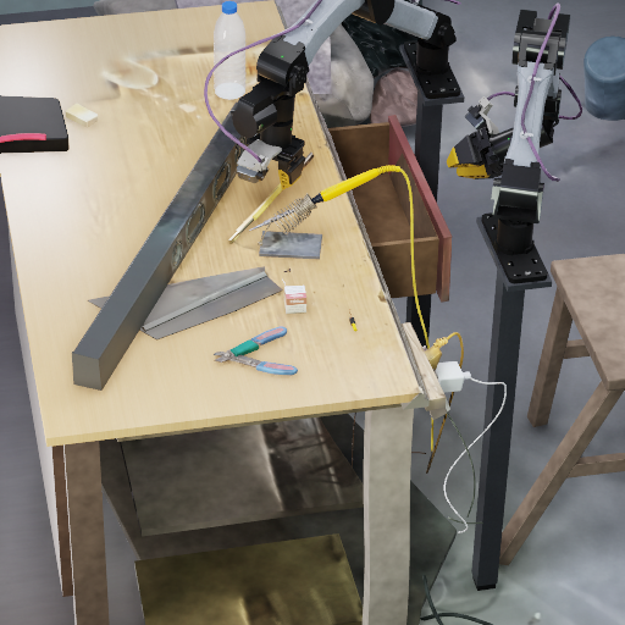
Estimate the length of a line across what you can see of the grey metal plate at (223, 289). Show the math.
Physical size ≈ 23.3 cm
Edge pixels: (147, 317), (266, 274)
Size in the image = √((266 − 147)² + (317 − 274)²) = 127 px
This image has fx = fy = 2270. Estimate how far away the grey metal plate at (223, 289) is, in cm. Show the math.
Distance = focal length × physical size / size in the image = 2270 × 23.3 / 127 = 416.5 cm
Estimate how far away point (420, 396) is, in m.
3.755
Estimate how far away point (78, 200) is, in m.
4.164
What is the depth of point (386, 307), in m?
3.932
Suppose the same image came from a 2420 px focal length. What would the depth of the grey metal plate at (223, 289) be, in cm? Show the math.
Distance = focal length × physical size / size in the image = 2420 × 23.3 / 127 = 444.0 cm
